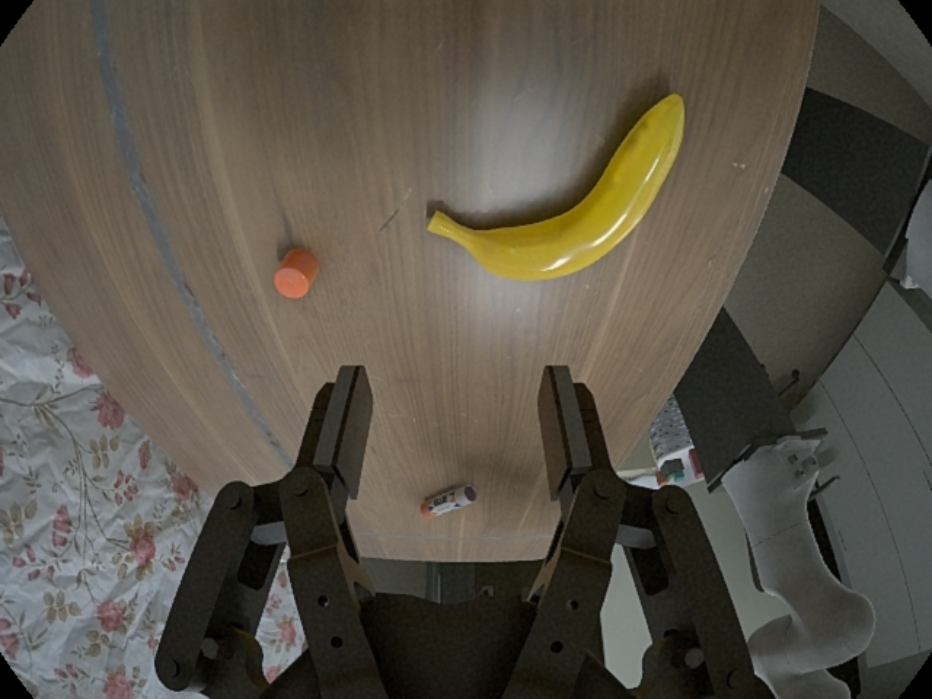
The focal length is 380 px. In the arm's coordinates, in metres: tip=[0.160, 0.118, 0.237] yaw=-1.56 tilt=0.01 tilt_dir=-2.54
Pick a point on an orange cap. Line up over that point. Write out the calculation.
Orange cap: pixel (305, 265)
Going straight down, the gripper lands at: (458, 199)
Error right in the image: about -0.105 m
Error up in the image: about -0.036 m
Image right, in the arm's axes = (cos(yaw), sin(yaw)) = (cos(-1.56), sin(-1.56)) = (0.011, -1.000)
Image up, in the arm's axes = (-sin(yaw), cos(yaw)) = (1.000, 0.011)
Move = error right * image right + error up * image up = -0.105 * (0.011, -1.000) + (-0.036) * (1.000, 0.011) = (-0.037, 0.105) m
Target = tip + move = (0.160, 0.118) + (-0.037, 0.105) = (0.123, 0.223) m
Distance to move = sqrt((-0.037)^2 + 0.105^2) = 0.111 m
Lined up before the move (within 0.02 m)? 0.111 >= 0.02, so no
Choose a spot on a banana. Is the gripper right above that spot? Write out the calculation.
Banana: pixel (511, 261)
Going straight down, the gripper lands at: (458, 199)
Error right in the image: about 0.032 m
Error up in the image: about -0.027 m
Image right, in the arm's axes = (cos(yaw), sin(yaw)) = (cos(-1.56), sin(-1.56)) = (0.011, -1.000)
Image up, in the arm's axes = (-sin(yaw), cos(yaw)) = (1.000, 0.011)
Move = error right * image right + error up * image up = 0.032 * (0.011, -1.000) + (-0.027) * (1.000, 0.011) = (-0.027, -0.032) m
Target = tip + move = (0.160, 0.118) + (-0.027, -0.032) = (0.133, 0.086) m
Distance to move = sqrt((-0.027)^2 + (-0.032)^2) = 0.042 m
Lined up (within 0.02 m)? 0.042 >= 0.02, so no
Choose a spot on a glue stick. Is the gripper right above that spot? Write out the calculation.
Glue stick: pixel (468, 491)
Going straight down, the gripper lands at: (458, 199)
Error right in the image: about 0.009 m
Error up in the image: about -0.399 m
Image right, in the arm's axes = (cos(yaw), sin(yaw)) = (cos(-1.56), sin(-1.56)) = (0.011, -1.000)
Image up, in the arm's axes = (-sin(yaw), cos(yaw)) = (1.000, 0.011)
Move = error right * image right + error up * image up = 0.009 * (0.011, -1.000) + (-0.399) * (1.000, 0.011) = (-0.399, -0.013) m
Target = tip + move = (0.160, 0.118) + (-0.399, -0.013) = (-0.239, 0.105) m
Distance to move = sqrt((-0.399)^2 + (-0.013)^2) = 0.399 m
Lined up (within 0.02 m)? 0.399 >= 0.02, so no
